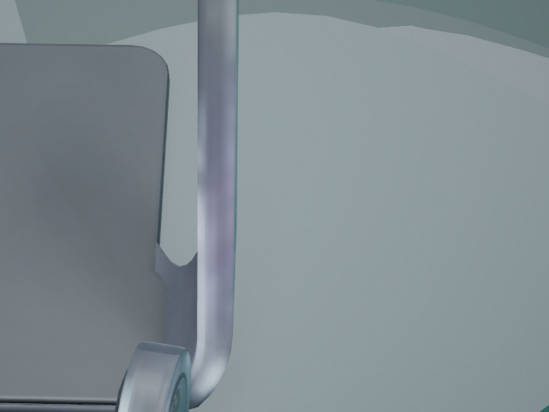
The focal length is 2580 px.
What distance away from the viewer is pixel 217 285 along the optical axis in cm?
72.3

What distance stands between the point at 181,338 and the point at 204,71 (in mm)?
84

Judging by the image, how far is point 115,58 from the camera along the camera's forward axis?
0.825m

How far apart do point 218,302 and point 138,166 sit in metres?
0.083

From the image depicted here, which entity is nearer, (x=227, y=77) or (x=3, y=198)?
(x=227, y=77)

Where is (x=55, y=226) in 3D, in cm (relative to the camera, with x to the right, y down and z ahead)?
(-6.6, 0.6, 77.7)

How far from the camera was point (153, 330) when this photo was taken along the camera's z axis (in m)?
0.749

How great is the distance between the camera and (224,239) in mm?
719

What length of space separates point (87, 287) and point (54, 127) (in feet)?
0.219

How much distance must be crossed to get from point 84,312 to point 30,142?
71mm

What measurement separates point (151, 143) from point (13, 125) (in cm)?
4.4

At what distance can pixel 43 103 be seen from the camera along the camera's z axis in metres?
0.811

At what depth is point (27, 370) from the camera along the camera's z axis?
739 mm

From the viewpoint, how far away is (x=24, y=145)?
0.799 metres

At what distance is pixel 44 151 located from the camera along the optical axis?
2.615 ft

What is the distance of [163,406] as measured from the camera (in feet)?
1.909

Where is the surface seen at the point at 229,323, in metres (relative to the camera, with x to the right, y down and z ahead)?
(-0.013, 0.033, 0.727)

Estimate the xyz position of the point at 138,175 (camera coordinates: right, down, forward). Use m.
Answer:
(-0.042, -0.009, 0.791)

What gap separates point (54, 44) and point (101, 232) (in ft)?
0.272
